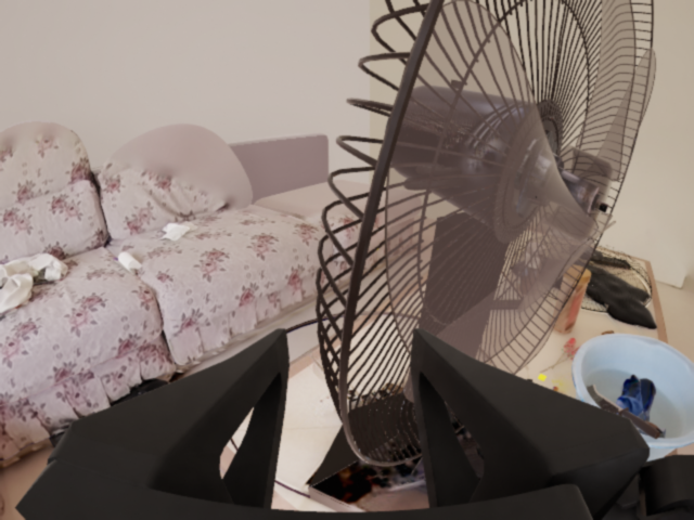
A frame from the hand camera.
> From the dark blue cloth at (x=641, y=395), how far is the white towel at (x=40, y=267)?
168.9 cm
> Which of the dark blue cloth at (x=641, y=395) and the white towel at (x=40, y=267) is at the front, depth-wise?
The dark blue cloth
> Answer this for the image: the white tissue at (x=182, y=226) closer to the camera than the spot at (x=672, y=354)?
No
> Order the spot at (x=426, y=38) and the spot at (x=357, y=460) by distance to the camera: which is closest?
The spot at (x=426, y=38)
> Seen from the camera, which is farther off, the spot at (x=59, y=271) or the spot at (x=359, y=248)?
The spot at (x=59, y=271)
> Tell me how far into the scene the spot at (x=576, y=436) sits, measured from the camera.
3.7 cm
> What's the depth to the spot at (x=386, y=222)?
11.6 cm
